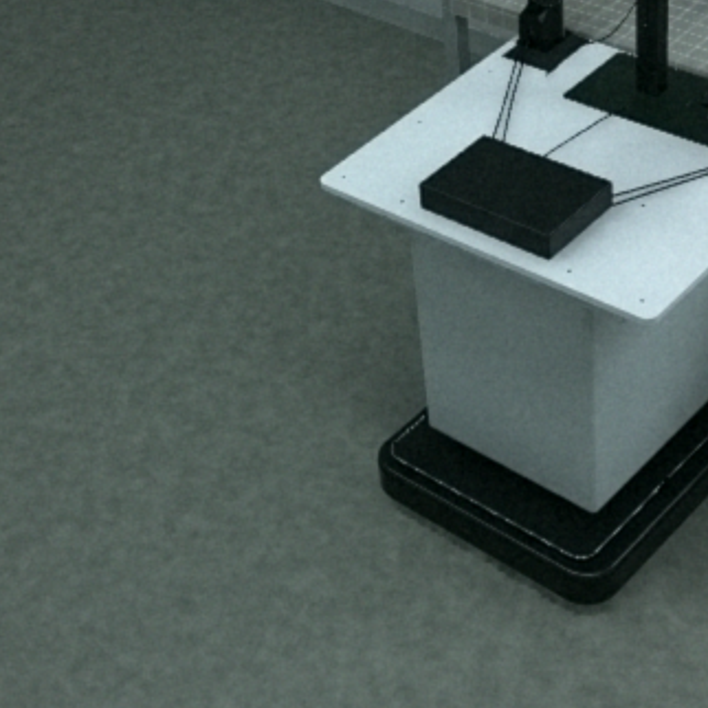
**Where along the depth axis is the black box located at (550,209), counting from the camera, in m? Answer in JSON.**
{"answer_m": 2.70}

**I need the actual distance from the black box located at (550,209) to the surface at (647,141), not the on-screen one. Report lengths in m. Answer in JSON.**
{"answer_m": 0.33}

**Give the 3D distance separating the surface at (438,695) and the surface at (361,179). Report lengths in m. Answer in JSON.**
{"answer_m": 0.94}

**How far back from the lens is the surface at (607,203), in m? Answer in JSON.**
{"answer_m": 2.76}

**How far into the scene is the surface at (438,695), counting from the camera, in m? Answer in JSON.**
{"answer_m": 2.97}

**How far is the surface at (647,141) from me, looking through this camera, in m? Answer in JSON.**
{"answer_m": 2.92}

